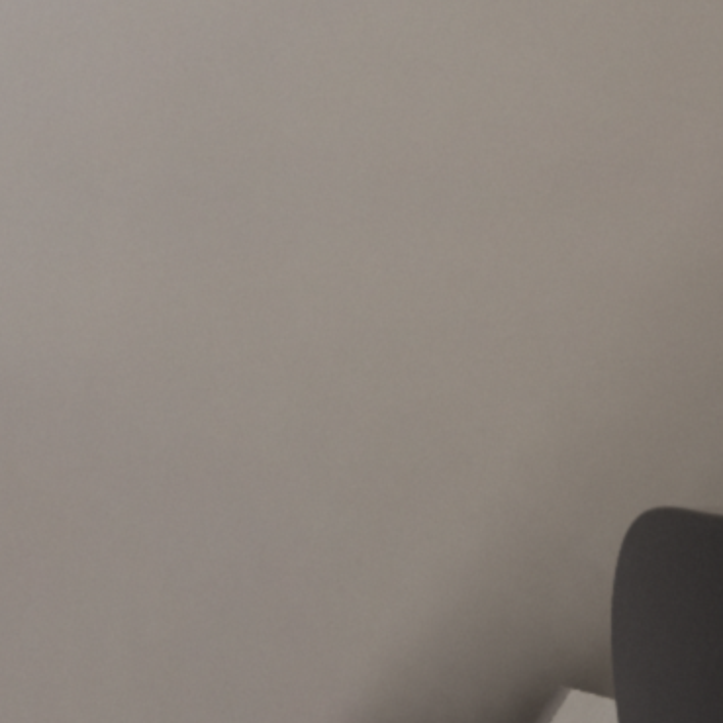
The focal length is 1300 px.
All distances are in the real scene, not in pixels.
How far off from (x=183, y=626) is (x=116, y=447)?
0.138 feet

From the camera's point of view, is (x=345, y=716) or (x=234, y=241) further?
(x=234, y=241)

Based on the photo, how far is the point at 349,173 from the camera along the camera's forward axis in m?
0.302

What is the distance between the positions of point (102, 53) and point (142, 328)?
0.071m

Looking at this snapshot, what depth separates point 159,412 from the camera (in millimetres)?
292

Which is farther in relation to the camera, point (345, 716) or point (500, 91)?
point (500, 91)

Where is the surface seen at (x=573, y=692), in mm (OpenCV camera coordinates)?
(38, 59, 238)

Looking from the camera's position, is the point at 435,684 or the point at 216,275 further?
the point at 216,275

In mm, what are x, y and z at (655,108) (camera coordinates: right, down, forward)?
(67, -58, 301)

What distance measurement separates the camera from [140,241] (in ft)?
0.988

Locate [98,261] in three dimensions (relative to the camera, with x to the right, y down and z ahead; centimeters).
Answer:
(-6.1, -2.3, 30.1)

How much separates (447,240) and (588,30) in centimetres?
6.1

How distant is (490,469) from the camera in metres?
0.285

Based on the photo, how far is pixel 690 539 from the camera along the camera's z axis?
89 millimetres

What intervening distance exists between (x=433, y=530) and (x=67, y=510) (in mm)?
81

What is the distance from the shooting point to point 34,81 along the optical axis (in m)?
0.312

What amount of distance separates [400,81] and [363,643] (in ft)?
0.424

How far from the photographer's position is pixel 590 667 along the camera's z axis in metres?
0.275

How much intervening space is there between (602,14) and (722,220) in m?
0.057

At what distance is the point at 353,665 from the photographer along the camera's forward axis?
0.911 feet

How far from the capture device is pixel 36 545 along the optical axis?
28.7cm
